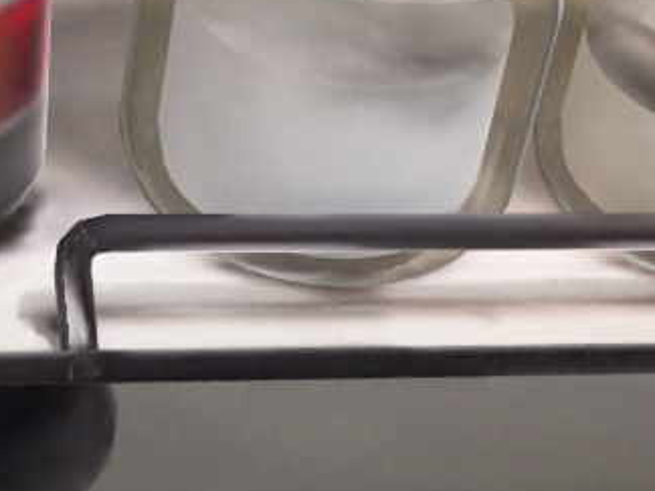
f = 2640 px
Judging by eye, the surface at (488,289) is 19.6 inches from the camera.
The surface at (112,413) lies at roughly 20.7 inches from the camera.
Judging by eye, the surface at (223,350) is 18.4 inches from the camera.
The distance from the camera to the surface at (168,293) is 18.9 inches.
